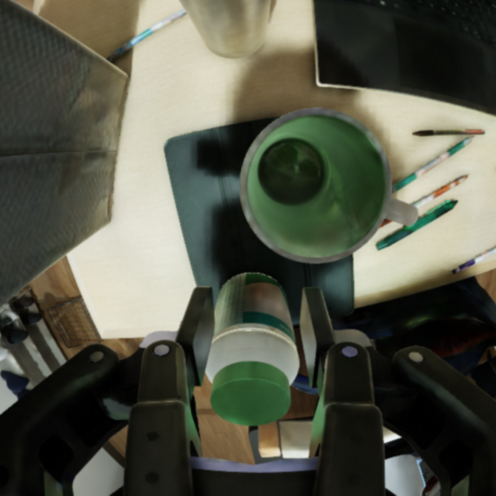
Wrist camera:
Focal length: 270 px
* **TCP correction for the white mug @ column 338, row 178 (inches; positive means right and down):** (+3, -2)
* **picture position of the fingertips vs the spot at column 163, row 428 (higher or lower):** higher
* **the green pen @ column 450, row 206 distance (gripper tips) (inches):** 13
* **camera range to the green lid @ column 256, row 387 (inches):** 7
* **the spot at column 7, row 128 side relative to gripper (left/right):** left
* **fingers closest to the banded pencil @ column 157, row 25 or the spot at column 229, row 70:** spot at column 229, row 70
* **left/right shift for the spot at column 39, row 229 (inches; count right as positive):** -7
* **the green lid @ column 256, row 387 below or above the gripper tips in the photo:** below
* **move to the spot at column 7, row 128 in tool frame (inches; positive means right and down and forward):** (-6, -4, +1)
